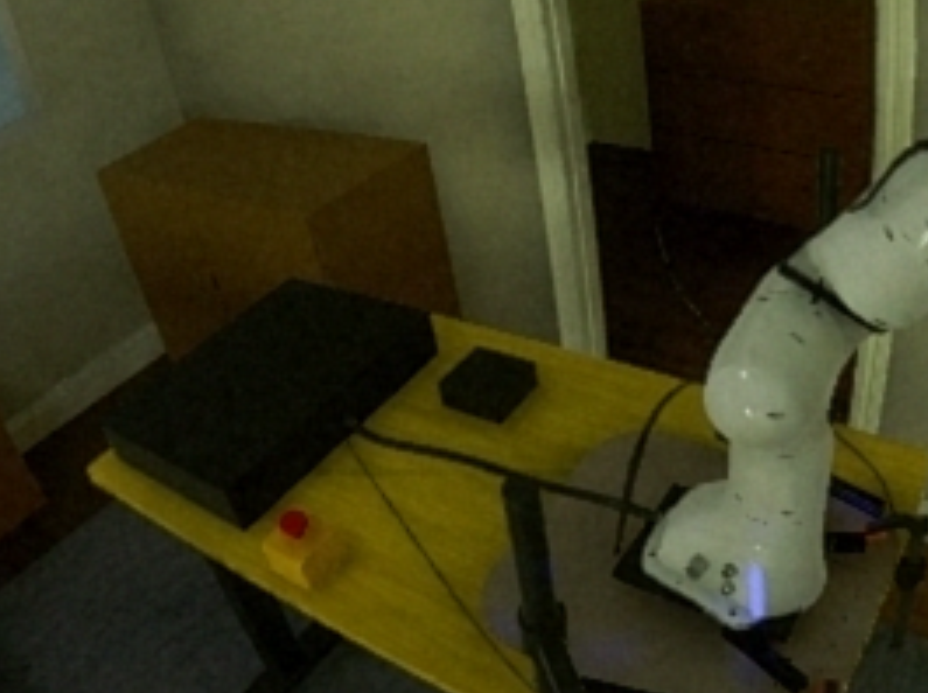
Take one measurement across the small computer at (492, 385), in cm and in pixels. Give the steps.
True size ~ 13.2 cm
Opposite edges: (449, 371), (528, 397)
Size in pixels = sqrt((528 - 449)**2 + (397 - 371)**2) = 83 px
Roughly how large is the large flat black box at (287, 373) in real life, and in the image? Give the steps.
True size ~ 49.2 cm
Opposite edges: (161, 486), (373, 297)
Size in pixels = sqrt((373 - 161)**2 + (486 - 297)**2) = 284 px
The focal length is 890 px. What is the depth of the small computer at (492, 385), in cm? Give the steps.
Depth = focal length * true size / size in pixels = 890 * 13.2 / 83 = 141.5 cm
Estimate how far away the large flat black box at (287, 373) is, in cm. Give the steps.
Depth = focal length * true size / size in pixels = 890 * 49.2 / 284 = 154.2 cm
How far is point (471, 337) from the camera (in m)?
1.557
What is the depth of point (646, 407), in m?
1.317
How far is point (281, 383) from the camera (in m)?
1.397
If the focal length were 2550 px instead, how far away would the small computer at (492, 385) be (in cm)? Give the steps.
Depth = focal length * true size / size in pixels = 2550 * 13.2 / 83 = 405.5 cm
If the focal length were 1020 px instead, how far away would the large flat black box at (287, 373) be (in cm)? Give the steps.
Depth = focal length * true size / size in pixels = 1020 * 49.2 / 284 = 176.7 cm
